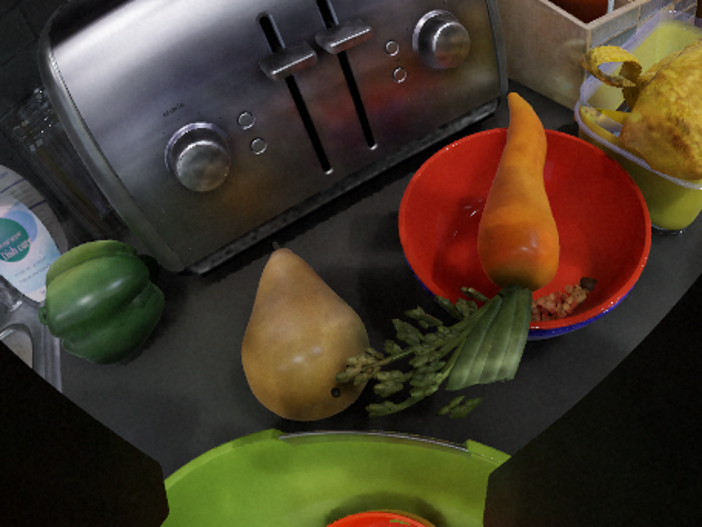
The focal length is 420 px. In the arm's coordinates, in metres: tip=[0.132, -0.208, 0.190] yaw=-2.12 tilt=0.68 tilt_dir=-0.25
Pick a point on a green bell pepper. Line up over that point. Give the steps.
Green bell pepper: at (119, 316)
Going straight down, the gripper lands at: (400, 513)
Error right in the picture ≈ -0.174 m
Error up in the picture ≈ 0.103 m
Picture right, in the arm's axes = (cos(yaw), sin(yaw)) = (cos(-2.12), sin(-2.12)) = (-0.522, -0.853)
Picture up, in the arm's axes = (-sin(yaw), cos(yaw)) = (0.853, -0.522)
Move = error right × picture right + error up × picture up = -0.174 × (-0.522, -0.853) + 0.103 × (0.853, -0.522) = (0.179, 0.095) m
Target = tip + move = (0.132, -0.208) + (0.179, 0.095) = (0.311, -0.113) m
Distance to move = √(0.179² + 0.095²) = 0.203 m
Lined up before moving (within 0.02 m)? 0.203 ≥ 0.02, so no
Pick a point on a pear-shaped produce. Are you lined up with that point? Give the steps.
Pear-shaped produce: at (282, 350)
Going straight down, the gripper lands at: (400, 513)
Error right in the picture ≈ -0.048 m
Error up in the picture ≈ 0.070 m
Picture right, in the arm's axes = (cos(yaw), sin(yaw)) = (cos(-2.12), sin(-2.12)) = (-0.522, -0.853)
Picture up, in the arm's axes = (-sin(yaw), cos(yaw)) = (0.853, -0.522)
Move = error right × picture right + error up × picture up = -0.048 × (-0.522, -0.853) + 0.070 × (0.853, -0.522) = (0.085, 0.004) m
Target = tip + move = (0.132, -0.208) + (0.085, 0.004) = (0.217, -0.204) m
Distance to move = √(0.085² + 0.004²) = 0.085 m
Lined up (within 0.02 m)? 0.085 ≥ 0.02, so no
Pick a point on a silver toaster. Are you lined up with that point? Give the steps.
Silver toaster: at (165, 62)
Going straight down, the gripper lands at: (400, 513)
Error right in the picture ≈ -0.096 m
Error up in the picture ≈ 0.186 m
Picture right, in the arm's axes = (cos(yaw), sin(yaw)) = (cos(-2.12), sin(-2.12)) = (-0.522, -0.853)
Picture up, in the arm's axes = (-sin(yaw), cos(yaw)) = (0.853, -0.522)
Move = error right × picture right + error up × picture up = -0.096 × (-0.522, -0.853) + 0.186 × (0.853, -0.522) = (0.209, -0.015) m
Target = tip + move = (0.132, -0.208) + (0.209, -0.015) = (0.341, -0.223) m
Distance to move = √(0.209² + (-0.015)²) = 0.210 m
Lined up (within 0.02 m)? 0.210 ≥ 0.02, so no
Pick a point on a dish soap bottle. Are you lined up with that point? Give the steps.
Dish soap bottle: at (10, 208)
Going straight down, the gripper lands at: (400, 513)
Error right in the picture ≈ -0.278 m
Error up in the picture ≈ 0.164 m
Picture right, in the arm's axes = (cos(yaw), sin(yaw)) = (cos(-2.12), sin(-2.12)) = (-0.522, -0.853)
Picture up, in the arm's axes = (-sin(yaw), cos(yaw)) = (0.853, -0.522)
Move = error right × picture right + error up × picture up = -0.278 × (-0.522, -0.853) + 0.164 × (0.853, -0.522) = (0.285, 0.152) m
Target = tip + move = (0.132, -0.208) + (0.285, 0.152) = (0.417, -0.056) m
Distance to move = √(0.285² + 0.152²) = 0.323 m
Lined up (within 0.02 m)? 0.323 ≥ 0.02, so no
